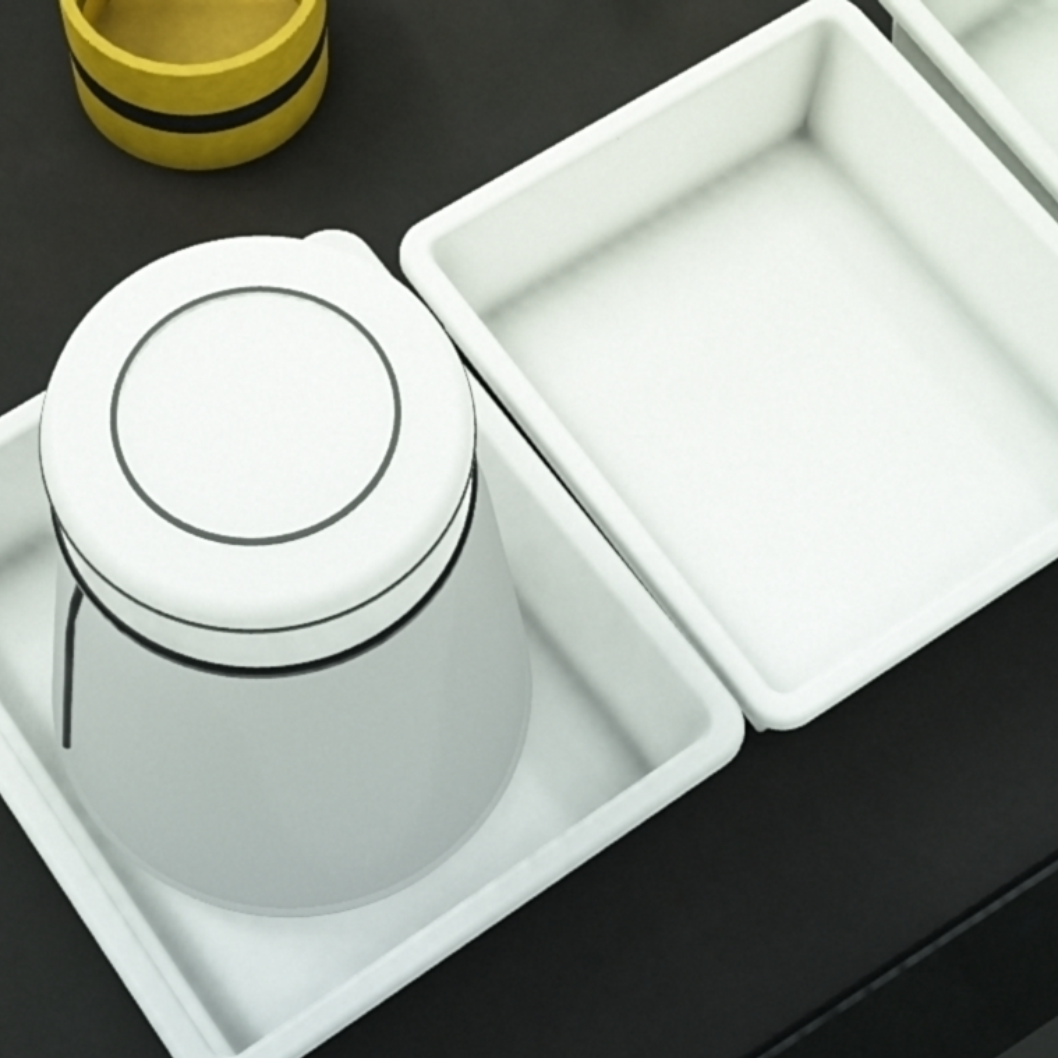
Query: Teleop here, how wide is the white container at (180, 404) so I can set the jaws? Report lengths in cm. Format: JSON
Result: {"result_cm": 9.4}
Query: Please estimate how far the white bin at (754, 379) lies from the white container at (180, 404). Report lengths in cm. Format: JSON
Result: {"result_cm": 25.1}
